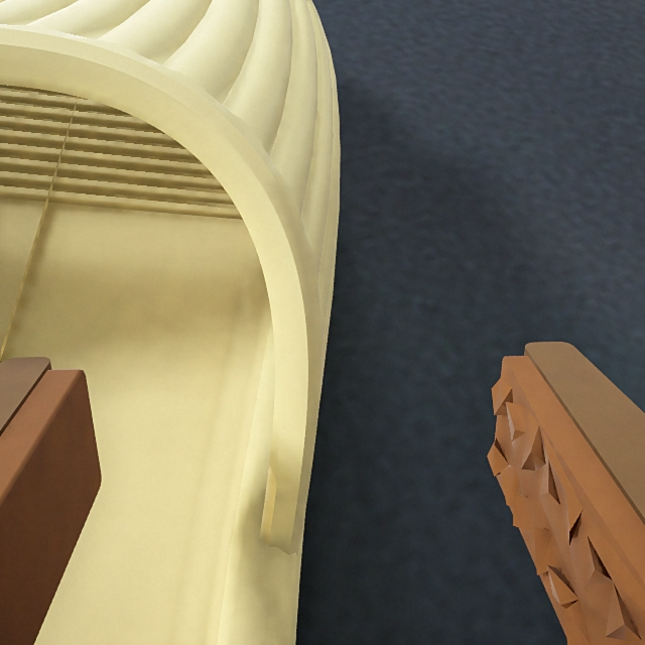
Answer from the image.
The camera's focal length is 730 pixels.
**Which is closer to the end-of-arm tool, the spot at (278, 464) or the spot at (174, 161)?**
the spot at (278, 464)

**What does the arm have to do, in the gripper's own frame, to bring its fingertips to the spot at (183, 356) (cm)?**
left 1.8 cm / down 1.5 cm / forward 4.7 cm

